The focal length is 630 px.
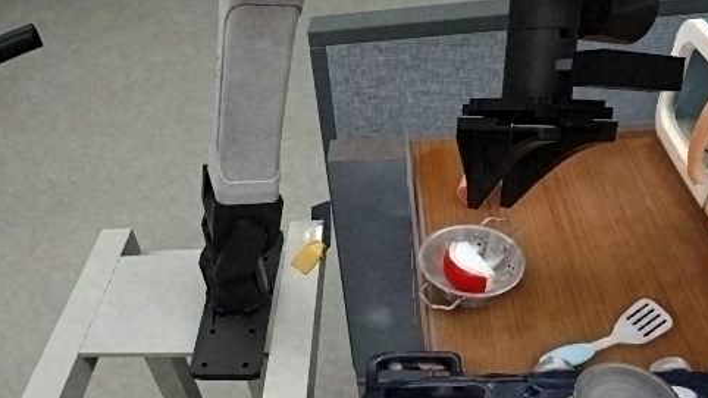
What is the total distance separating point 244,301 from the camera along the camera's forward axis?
0.61 meters

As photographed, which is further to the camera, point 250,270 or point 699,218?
point 699,218

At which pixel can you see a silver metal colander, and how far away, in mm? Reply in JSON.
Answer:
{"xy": [432, 253], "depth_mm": 651}

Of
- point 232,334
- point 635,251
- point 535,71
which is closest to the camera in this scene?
point 535,71

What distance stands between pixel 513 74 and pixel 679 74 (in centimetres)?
11.9

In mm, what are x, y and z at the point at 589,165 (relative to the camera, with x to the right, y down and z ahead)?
(269, -38, 782)

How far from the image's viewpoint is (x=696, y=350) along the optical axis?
0.57 metres

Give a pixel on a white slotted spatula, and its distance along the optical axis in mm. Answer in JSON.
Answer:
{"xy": [569, 351], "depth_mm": 567}

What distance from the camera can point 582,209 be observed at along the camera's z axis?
72.3 cm

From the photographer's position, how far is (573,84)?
19.19 inches

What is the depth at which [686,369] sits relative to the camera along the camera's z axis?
0.52 metres

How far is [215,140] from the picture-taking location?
0.53 meters

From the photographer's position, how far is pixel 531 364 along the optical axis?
57.2cm

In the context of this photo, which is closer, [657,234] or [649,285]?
[649,285]

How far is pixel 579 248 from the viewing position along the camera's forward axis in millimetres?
677

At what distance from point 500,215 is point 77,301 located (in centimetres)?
47.9

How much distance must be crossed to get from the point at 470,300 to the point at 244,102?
11.63 inches

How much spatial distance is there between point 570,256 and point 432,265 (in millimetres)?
142

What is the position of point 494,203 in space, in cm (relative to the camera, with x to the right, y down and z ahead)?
(15.3, 0.6, 74.2)
